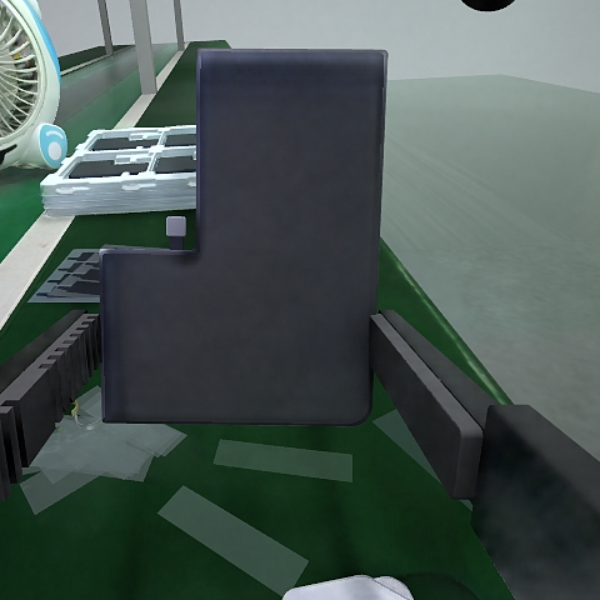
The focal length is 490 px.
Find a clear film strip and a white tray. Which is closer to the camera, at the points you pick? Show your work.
Clear film strip: at (235, 549), depth ~ 18.9 cm
White tray: at (60, 181), depth ~ 51.8 cm
Comparison: 18.9 < 51.8
Closer to the camera: clear film strip
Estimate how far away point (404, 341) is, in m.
0.10
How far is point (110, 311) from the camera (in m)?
0.12
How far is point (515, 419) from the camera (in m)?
0.06
